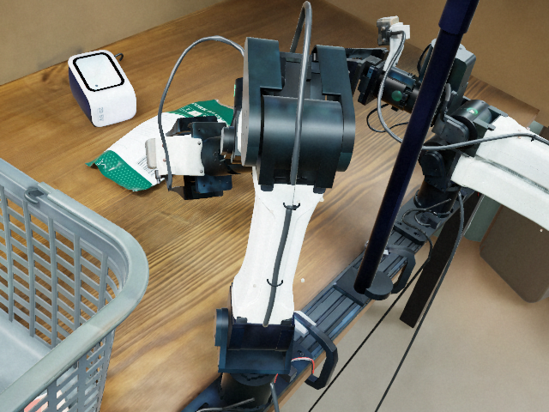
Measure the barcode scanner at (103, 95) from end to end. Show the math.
Actual span: about 14.0 cm
Opposite edges: (91, 51), (112, 124)
Span in pixels = sqrt((112 - 91)^2 + (124 - 51)^2) = 76 px
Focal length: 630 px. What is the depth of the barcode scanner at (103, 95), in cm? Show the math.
Distance = focal length * actual span / span in pixels = 630 * 14.0 / 76 = 116.1 cm
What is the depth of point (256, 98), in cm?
52.4
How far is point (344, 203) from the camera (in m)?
1.117
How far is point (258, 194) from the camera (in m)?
0.563
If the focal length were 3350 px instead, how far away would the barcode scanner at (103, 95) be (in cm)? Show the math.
Distance = focal length * actual span / span in pixels = 3350 * 14.0 / 76 = 617.1 cm
